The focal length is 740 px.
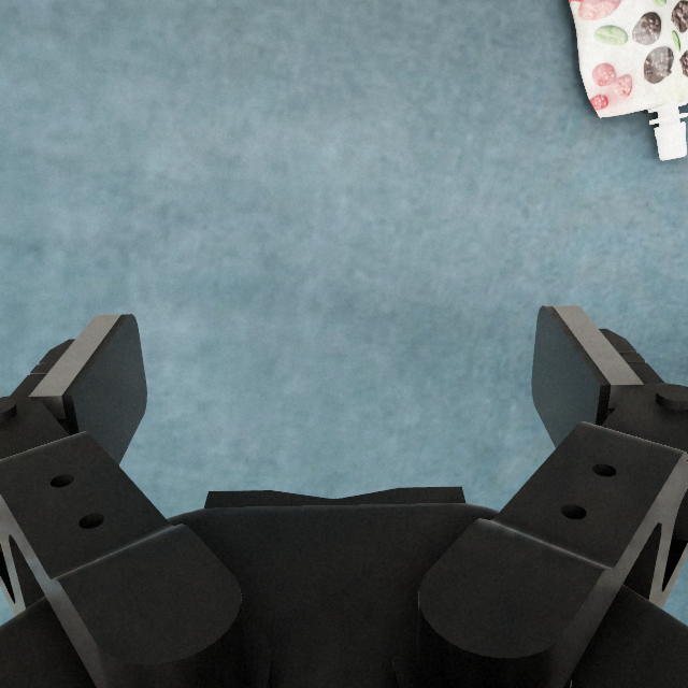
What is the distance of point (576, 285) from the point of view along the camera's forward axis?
0.426 metres

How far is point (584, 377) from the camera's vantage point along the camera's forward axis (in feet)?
0.390

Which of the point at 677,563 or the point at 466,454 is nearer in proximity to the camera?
the point at 677,563

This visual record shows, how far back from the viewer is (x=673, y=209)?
426 mm

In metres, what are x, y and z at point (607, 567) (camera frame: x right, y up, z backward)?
(0.024, -0.020, -0.066)

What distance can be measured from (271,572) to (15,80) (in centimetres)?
36.8

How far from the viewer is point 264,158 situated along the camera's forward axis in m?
0.391

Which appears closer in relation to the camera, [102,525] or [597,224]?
[102,525]

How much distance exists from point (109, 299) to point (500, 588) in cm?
36.2

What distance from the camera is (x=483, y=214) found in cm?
41.2

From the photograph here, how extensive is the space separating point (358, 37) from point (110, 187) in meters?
0.152

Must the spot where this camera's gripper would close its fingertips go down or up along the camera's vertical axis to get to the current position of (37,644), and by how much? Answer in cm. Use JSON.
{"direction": "down", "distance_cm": 2.7}

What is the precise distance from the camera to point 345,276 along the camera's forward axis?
1.336 feet

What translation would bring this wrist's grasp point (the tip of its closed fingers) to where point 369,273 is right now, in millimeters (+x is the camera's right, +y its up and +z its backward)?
(15, 39, -255)

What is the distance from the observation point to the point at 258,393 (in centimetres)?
41.1

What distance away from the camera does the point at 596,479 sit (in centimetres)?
7.9

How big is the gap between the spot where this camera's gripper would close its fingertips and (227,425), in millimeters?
270

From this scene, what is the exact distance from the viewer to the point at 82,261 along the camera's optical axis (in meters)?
0.387

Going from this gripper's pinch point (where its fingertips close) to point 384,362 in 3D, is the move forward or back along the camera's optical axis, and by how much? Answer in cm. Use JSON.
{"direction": "forward", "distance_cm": 26.5}

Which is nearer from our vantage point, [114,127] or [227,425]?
[114,127]

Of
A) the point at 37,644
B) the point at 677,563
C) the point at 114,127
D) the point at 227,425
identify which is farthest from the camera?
the point at 227,425

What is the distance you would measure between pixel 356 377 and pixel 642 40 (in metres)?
0.236

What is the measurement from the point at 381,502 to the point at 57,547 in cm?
3.6

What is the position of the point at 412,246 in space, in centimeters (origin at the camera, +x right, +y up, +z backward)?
(3.8, 5.4, -41.0)

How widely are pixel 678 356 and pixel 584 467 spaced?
1.315 feet

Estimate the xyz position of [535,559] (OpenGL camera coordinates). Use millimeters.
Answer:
(17, -19, -64)

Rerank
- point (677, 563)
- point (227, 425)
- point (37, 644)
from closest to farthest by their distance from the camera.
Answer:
point (37, 644), point (677, 563), point (227, 425)
